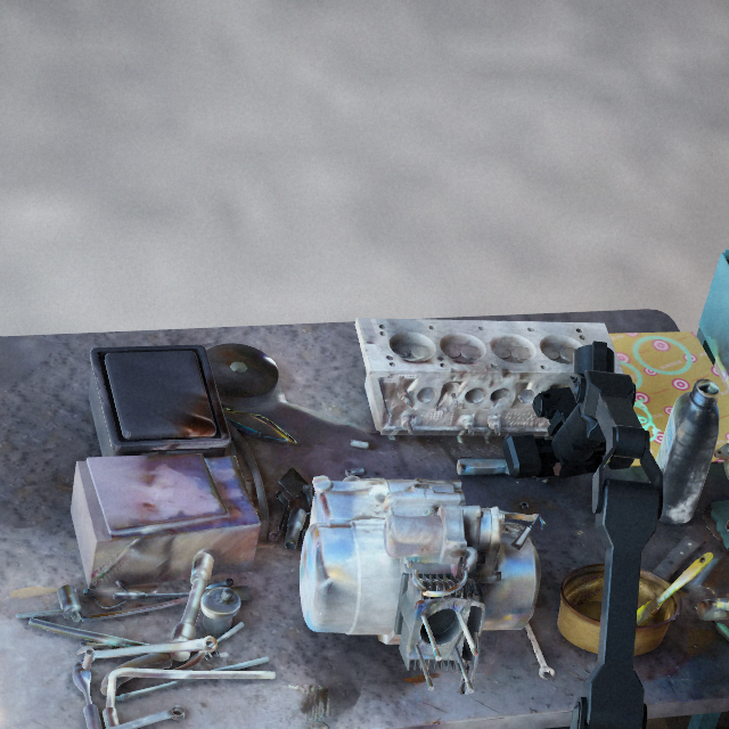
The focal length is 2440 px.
The bent socket wrench near (156, 673) — depth?
A) 1.82 m
B) 3.05 m
C) 1.09 m
B
I'd like the distance from the camera to the bulky engine component near (359, 550).
A) 5.37 m
B) 3.08 m
B
How far is the spot at pixel (286, 545) from me, looking through this camera?
A) 3.30 m
B) 5.77 m
C) 1.89 m
A
Using depth, how far is the metal bottle near (693, 409) from the bulky engine component near (359, 550)?
A) 0.21 m
B) 0.34 m
C) 0.57 m
D) 0.94 m
C
Along the viewing direction, how far away is the spot at pixel (401, 641)?
A) 3.08 m
B) 1.92 m
A
Compute the depth of the metal bottle near (693, 409) in camera coordinates.
A) 1.78 m
B) 3.36 m
B
what depth is the spot at pixel (124, 611) at
A) 3.14 m
B) 1.65 m
C) 0.86 m
A
